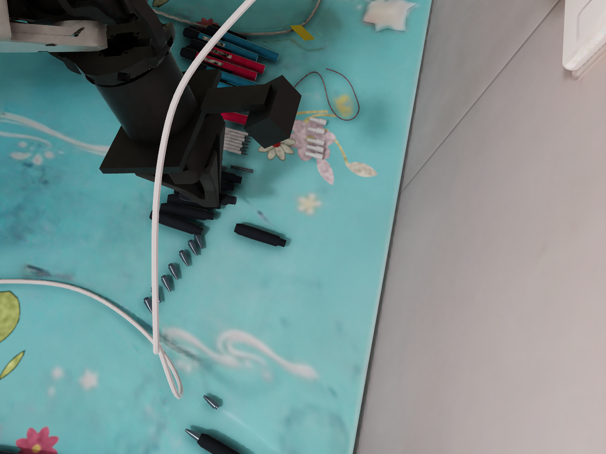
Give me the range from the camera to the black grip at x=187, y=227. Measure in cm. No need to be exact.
It's roughly 54 cm from the lens.
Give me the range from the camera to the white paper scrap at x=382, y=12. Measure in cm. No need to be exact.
It's roughly 71 cm from the lens.
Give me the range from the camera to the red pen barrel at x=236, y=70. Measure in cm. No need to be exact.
It's roughly 62 cm from the lens.
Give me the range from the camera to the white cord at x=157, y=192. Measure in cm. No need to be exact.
It's roughly 33 cm from the lens.
